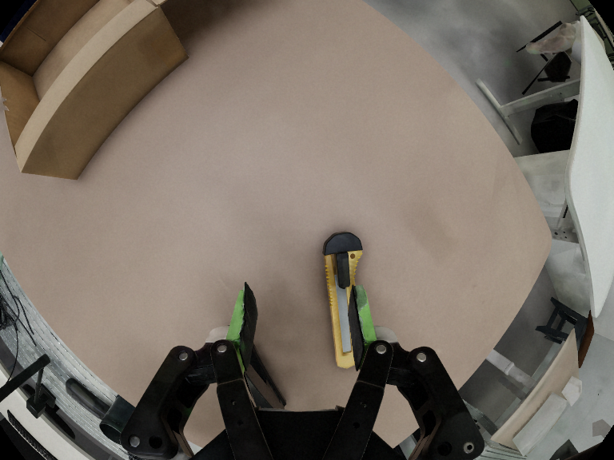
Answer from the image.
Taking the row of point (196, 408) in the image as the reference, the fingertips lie above it.
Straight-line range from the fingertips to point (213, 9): 31.4 cm.
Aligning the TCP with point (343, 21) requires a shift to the right.
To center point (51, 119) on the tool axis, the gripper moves 20.1 cm left and 13.2 cm up.
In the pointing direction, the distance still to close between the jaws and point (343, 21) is 19.0 cm.
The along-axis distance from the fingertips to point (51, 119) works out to 3.0 cm.
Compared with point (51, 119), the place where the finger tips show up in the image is lower.
